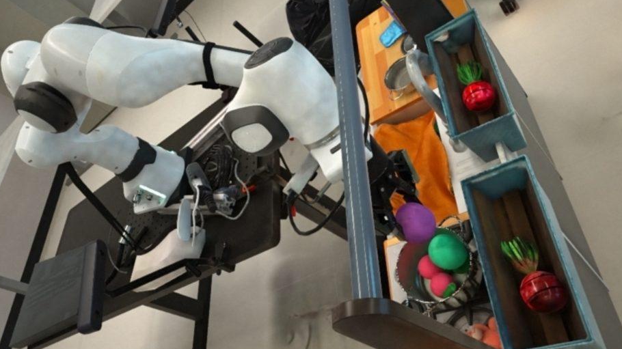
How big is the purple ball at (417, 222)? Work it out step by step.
Actual size ~ 6.5 cm
Opposite edges: (407, 202), (427, 240)
Size in pixels = sqrt((427 - 407)**2 + (240 - 202)**2) = 43 px
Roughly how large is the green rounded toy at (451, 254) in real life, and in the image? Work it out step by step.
Actual size ~ 5.9 cm
Opposite edges: (430, 243), (464, 261)
Size in pixels = sqrt((464 - 430)**2 + (261 - 243)**2) = 38 px
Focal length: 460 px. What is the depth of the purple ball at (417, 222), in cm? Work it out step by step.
Depth = focal length * actual size / size in pixels = 460 * 6.5 / 43 = 69.5 cm
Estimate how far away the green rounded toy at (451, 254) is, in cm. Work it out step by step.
Depth = focal length * actual size / size in pixels = 460 * 5.9 / 38 = 71.4 cm
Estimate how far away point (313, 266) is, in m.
1.854
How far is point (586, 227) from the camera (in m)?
1.236
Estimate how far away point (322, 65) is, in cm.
190.2
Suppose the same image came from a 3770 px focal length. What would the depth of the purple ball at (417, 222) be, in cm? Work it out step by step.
Depth = focal length * actual size / size in pixels = 3770 * 6.5 / 43 = 569.9 cm
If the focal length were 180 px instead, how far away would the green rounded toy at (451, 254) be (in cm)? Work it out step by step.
Depth = focal length * actual size / size in pixels = 180 * 5.9 / 38 = 27.9 cm
